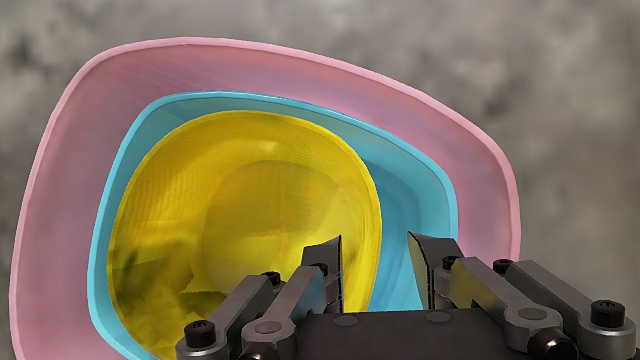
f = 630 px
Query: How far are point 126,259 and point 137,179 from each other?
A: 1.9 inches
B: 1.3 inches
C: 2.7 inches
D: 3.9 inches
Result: B
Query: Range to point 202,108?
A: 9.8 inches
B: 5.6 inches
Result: A
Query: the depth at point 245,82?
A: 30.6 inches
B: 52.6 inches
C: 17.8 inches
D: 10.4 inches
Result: D
